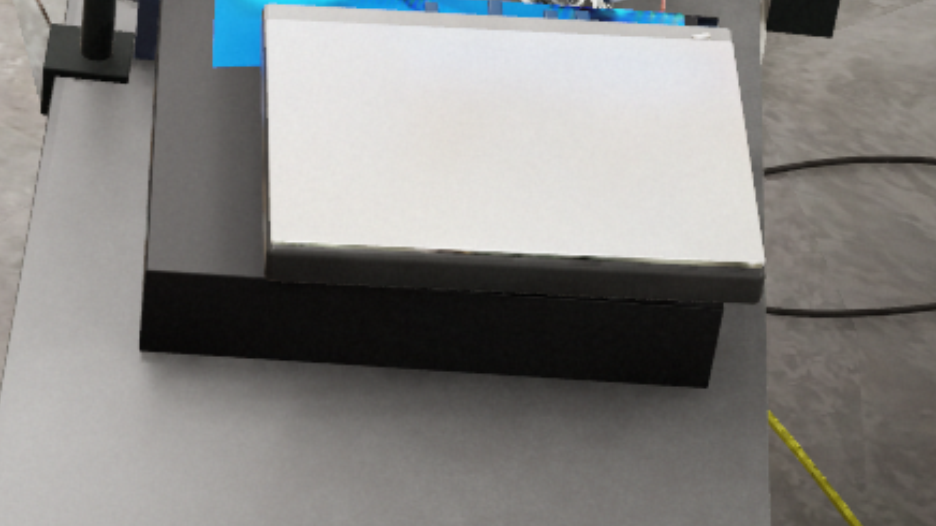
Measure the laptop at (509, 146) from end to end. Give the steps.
True size ≈ 38.4 cm
Edge pixels: (262, 134), (749, 158)
Size in pixels = √((749 - 262)² + (158 - 134)²) = 488 px
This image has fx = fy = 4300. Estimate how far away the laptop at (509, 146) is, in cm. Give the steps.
Distance from the camera = focal length × true size / size in pixels = 4300 × 38.4 / 488 = 338.4 cm
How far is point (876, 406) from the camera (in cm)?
448.0
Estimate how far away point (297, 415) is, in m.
3.313
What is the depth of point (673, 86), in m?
3.448
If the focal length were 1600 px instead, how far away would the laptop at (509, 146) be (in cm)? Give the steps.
Distance from the camera = focal length × true size / size in pixels = 1600 × 38.4 / 488 = 125.9 cm
